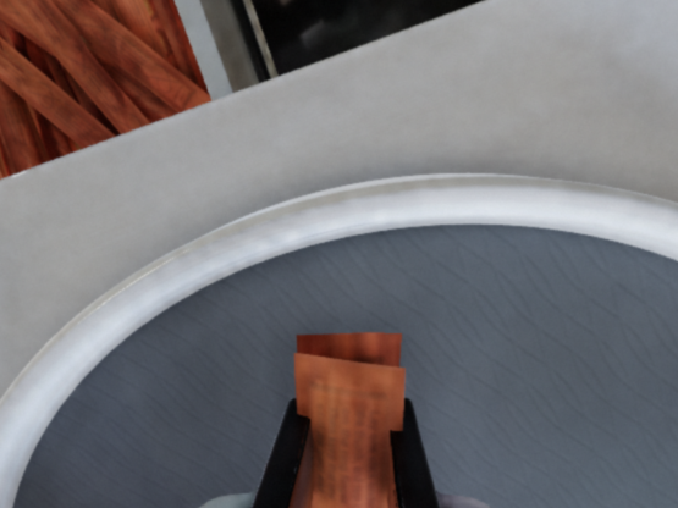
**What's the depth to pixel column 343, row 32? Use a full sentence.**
From the lens, pixel column 343, row 32 is about 899 mm away.

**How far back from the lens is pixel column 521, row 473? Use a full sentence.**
The range from the camera to pixel column 521, row 473 is 127 mm.

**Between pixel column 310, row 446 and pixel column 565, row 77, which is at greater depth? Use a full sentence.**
For pixel column 310, row 446 versus pixel column 565, row 77, the deeper object is pixel column 565, row 77.

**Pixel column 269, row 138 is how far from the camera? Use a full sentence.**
Measured from the camera, pixel column 269, row 138 is 133 mm away.

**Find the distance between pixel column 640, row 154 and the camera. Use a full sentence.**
Relative to the camera, pixel column 640, row 154 sits at a depth of 122 mm.

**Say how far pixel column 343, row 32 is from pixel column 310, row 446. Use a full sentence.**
As the crow flies, pixel column 343, row 32 to pixel column 310, row 446 is 1048 mm.

